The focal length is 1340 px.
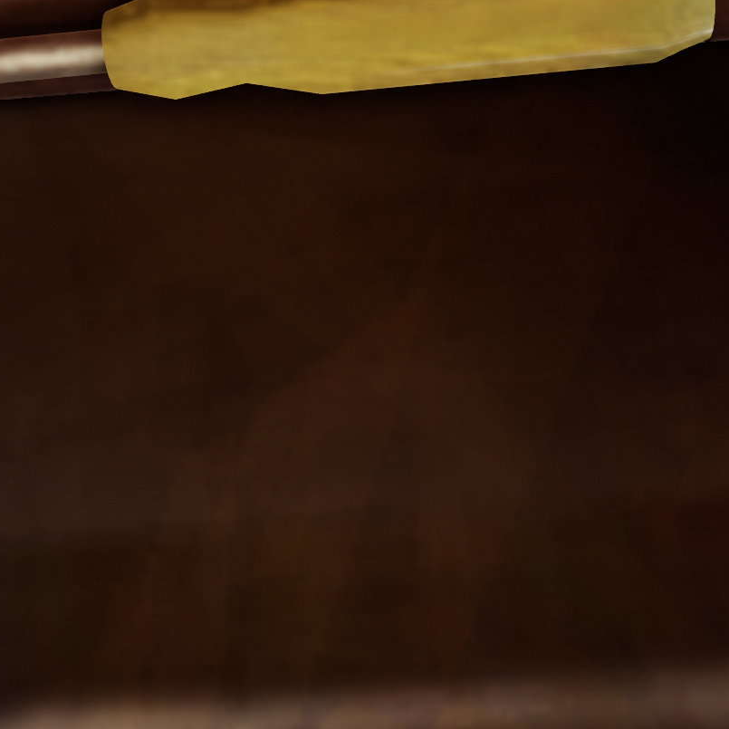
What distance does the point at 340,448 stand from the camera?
6.29 inches

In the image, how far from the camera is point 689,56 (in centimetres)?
19.5

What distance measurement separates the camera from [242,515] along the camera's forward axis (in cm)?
15.6

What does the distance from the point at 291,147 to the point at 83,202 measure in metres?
0.03

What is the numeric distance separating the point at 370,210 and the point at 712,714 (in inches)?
3.17

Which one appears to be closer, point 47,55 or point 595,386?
point 595,386

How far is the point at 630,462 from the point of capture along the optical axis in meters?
0.15

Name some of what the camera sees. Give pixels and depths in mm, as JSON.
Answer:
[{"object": "screwdriver", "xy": [449, 5], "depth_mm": 172}]

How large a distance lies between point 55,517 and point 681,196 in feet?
0.30

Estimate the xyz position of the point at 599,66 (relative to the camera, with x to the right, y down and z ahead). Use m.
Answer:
(0.032, -0.041, 0.181)

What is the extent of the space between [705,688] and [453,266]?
63 millimetres

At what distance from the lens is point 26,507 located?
0.522 feet

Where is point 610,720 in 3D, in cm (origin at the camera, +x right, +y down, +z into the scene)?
(2.5, 3.6, 13.7)

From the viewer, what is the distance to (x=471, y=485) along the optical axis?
0.508 ft

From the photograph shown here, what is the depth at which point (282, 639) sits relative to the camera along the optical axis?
0.15 m

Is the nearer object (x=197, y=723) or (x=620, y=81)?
(x=197, y=723)

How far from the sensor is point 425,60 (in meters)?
0.17

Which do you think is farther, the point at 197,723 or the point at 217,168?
the point at 217,168
